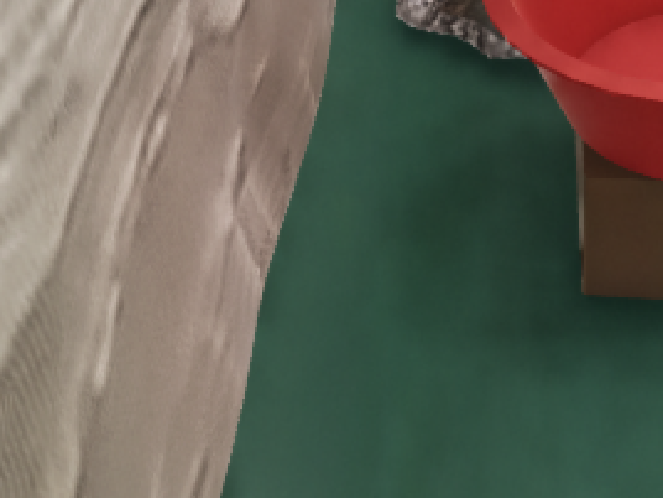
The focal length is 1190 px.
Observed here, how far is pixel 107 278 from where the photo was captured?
1.032 feet

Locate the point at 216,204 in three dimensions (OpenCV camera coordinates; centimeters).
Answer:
(-3.8, -1.5, 39.0)

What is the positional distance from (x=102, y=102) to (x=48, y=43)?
33mm

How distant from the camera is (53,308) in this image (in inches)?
11.08

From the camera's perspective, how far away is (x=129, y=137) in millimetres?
331

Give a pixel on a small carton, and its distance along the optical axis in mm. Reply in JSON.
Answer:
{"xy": [634, 251], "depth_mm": 459}

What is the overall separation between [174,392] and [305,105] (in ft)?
0.548

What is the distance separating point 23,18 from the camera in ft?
0.898

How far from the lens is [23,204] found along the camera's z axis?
277 millimetres

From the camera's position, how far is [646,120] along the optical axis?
0.393 metres

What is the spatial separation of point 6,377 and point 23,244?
0.101 ft

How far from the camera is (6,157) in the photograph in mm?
273

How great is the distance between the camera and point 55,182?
0.933ft

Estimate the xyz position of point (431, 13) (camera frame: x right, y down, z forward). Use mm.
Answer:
(50, -117, 584)
